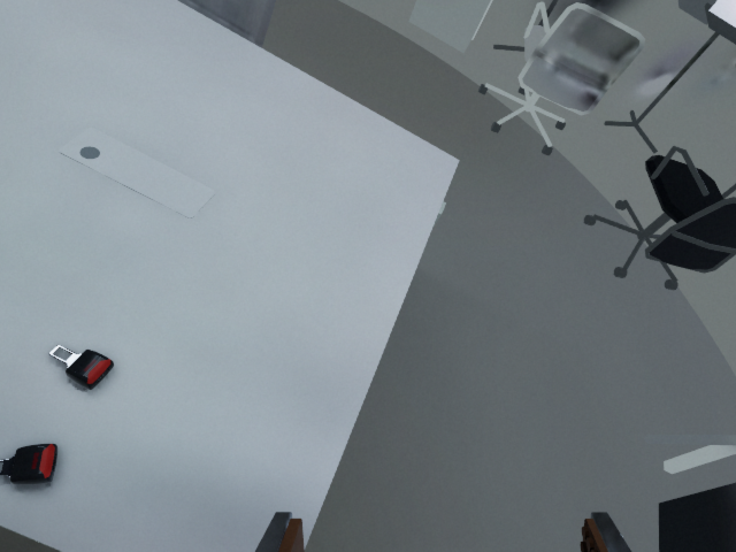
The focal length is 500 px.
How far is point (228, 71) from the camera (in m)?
1.32
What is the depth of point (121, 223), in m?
0.97
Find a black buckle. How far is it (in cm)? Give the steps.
Position in the image: (24, 473)
Edge pixels: (20, 447), (20, 485)
Apparent span = 485 − 447 = 38 px
Physical span ≈ 5.0 cm
Distance from the camera = focal length × physical span ÷ apparent span = 500 × 5.0 ÷ 38 = 65.8 cm
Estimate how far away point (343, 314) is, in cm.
104.9
